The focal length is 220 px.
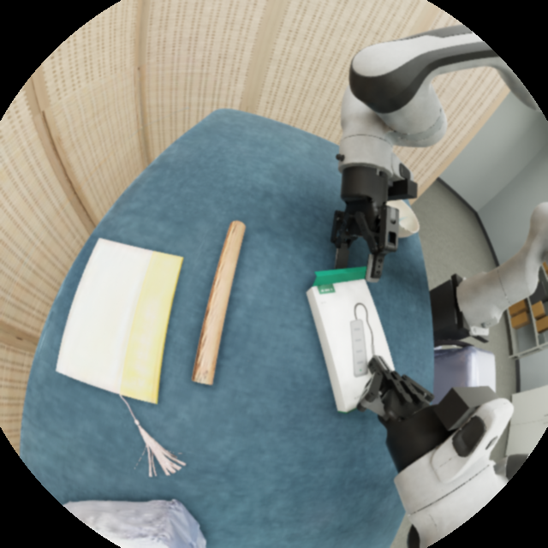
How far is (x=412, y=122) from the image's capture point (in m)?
0.182

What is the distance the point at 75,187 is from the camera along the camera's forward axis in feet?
1.464

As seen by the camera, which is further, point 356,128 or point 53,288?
point 53,288

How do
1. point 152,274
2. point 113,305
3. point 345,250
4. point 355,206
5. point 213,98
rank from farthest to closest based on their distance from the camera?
point 213,98, point 345,250, point 355,206, point 152,274, point 113,305

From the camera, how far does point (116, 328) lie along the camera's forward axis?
22.5cm

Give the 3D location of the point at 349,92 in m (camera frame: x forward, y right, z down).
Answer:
(0.249, 0.124, -0.297)

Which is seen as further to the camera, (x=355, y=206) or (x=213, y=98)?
(x=213, y=98)

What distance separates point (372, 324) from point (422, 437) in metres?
0.208

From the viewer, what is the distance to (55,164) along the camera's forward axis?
32.4cm

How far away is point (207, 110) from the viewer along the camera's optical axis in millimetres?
747

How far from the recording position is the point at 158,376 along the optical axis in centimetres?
22.1

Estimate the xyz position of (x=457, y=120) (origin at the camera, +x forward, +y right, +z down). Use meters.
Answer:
(0.560, 0.860, -0.720)

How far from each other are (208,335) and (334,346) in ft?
0.556

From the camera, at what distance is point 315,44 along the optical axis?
48.7 cm

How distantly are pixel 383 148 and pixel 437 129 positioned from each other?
0.090m

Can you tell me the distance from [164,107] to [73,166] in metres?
0.509

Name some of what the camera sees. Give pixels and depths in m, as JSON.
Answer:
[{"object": "brown wooden stick", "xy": [200, 375], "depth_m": 0.220}]

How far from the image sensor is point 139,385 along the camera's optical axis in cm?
20.6
